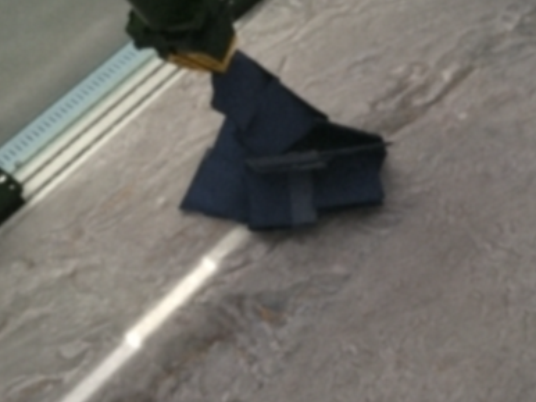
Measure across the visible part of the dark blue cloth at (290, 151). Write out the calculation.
Physical span ~ 20.8 cm
Edges: (218, 134), (378, 172)
Span in the image = sqrt((378 - 218)**2 + (172 - 134)**2) = 164 px
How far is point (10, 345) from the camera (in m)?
0.639
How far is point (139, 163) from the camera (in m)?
0.749
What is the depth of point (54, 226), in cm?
72.1
